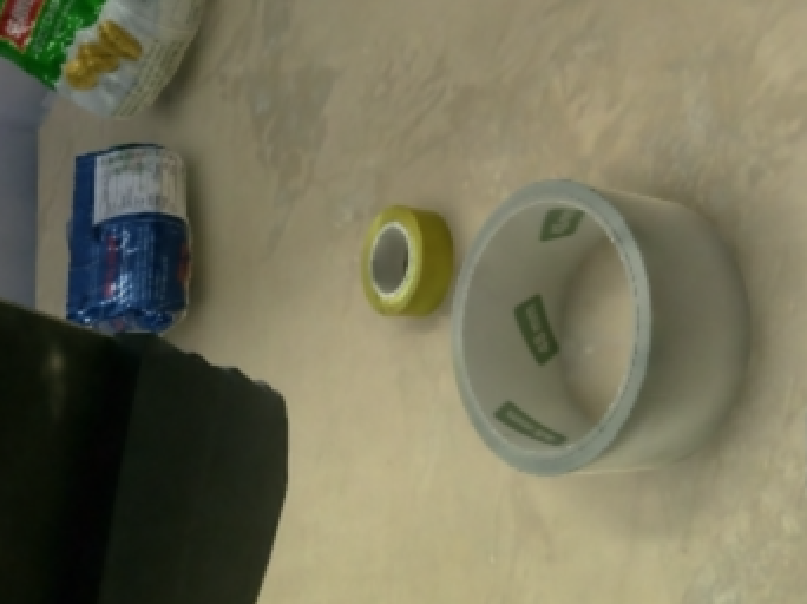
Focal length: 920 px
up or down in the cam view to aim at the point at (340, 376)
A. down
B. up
A
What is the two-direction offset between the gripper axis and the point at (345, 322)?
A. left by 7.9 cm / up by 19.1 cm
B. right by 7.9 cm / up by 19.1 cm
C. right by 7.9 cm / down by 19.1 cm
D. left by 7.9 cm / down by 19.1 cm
D
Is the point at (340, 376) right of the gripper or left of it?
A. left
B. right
A
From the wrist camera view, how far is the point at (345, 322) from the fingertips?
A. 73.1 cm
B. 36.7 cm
B
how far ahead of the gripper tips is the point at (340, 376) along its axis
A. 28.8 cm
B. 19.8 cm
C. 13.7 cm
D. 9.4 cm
A
